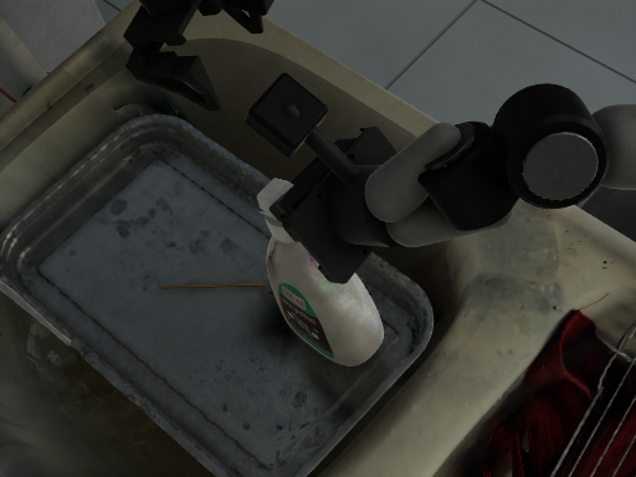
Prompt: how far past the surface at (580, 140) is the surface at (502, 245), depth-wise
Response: 37.1 centimetres

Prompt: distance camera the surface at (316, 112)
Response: 83.1 centimetres

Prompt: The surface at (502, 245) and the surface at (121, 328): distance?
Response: 37.9 centimetres

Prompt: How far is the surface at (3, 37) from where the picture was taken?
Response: 195.6 centimetres

